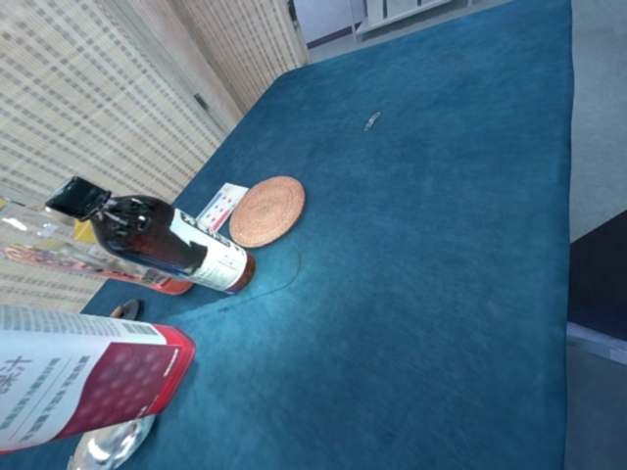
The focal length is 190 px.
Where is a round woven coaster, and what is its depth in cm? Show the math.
Position in the image: (268, 205)
Edges: (236, 243), (298, 181)
Apparent span = √((298 - 236)² + (243 - 181)²) = 88 px
Physical span ≈ 15.4 cm
Depth = focal length × physical span / apparent span = 190 × 15.4 / 88 = 33.2 cm
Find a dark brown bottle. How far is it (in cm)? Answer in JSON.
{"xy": [162, 235], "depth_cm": 16.8}
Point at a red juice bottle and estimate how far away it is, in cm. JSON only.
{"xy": [42, 399], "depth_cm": 10.1}
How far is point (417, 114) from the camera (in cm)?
31.2
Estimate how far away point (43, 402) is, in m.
0.101
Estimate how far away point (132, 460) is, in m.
0.212
